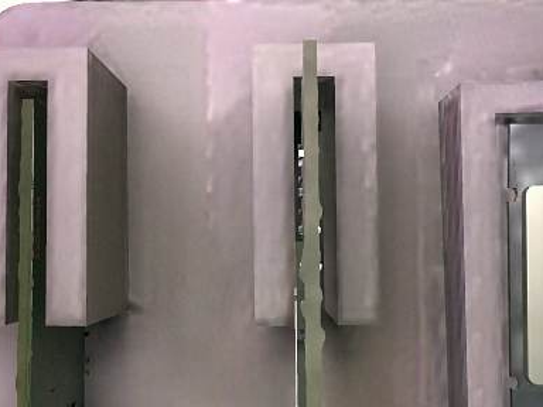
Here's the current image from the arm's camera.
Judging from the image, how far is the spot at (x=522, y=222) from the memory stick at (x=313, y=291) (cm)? 4.8 cm.
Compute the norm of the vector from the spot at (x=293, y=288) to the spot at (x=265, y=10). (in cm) 5.0 cm.
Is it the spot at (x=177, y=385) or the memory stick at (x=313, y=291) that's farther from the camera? The spot at (x=177, y=385).
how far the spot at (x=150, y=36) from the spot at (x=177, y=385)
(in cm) 5.6 cm.
